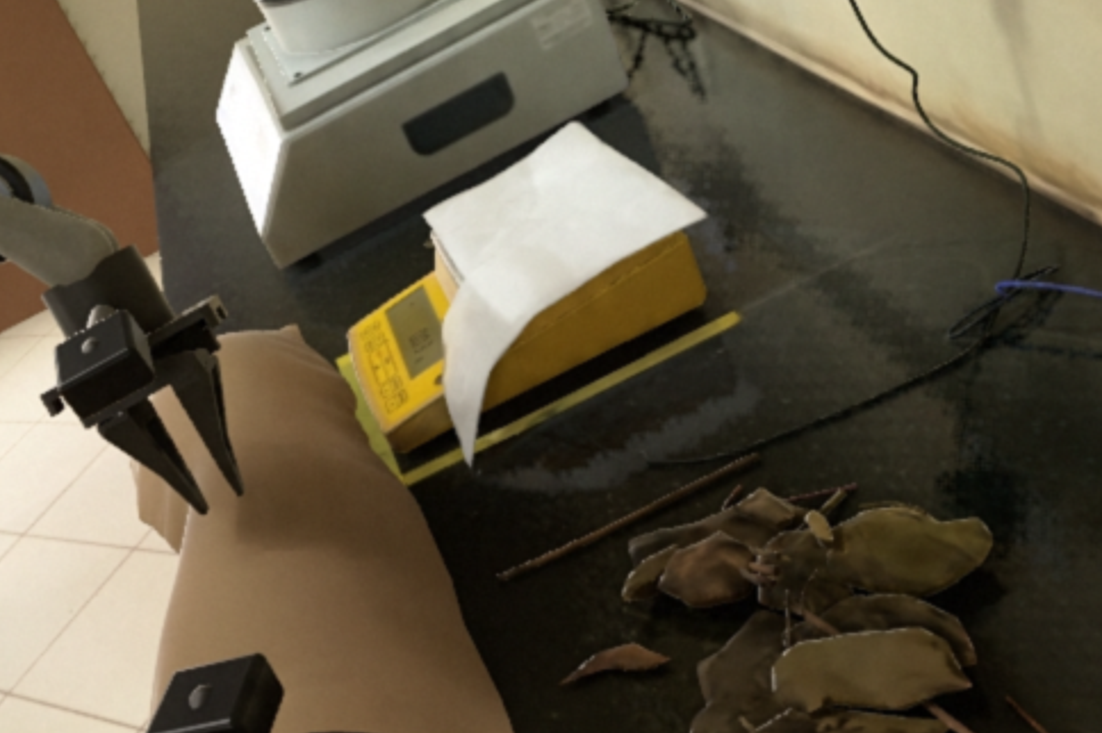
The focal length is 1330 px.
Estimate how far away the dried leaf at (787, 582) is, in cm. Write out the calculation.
Physical size: about 3.6 cm
Edges: (760, 601), (826, 557)
Size in pixels = sqrt((826 - 760)^2 + (601 - 557)^2) = 79 px
Distance from the camera = focal length * physical size / size in pixels = 1330 * 3.6 / 79 = 60.6 cm
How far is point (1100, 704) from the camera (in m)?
0.515
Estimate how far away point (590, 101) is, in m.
1.155
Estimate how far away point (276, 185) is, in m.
1.140
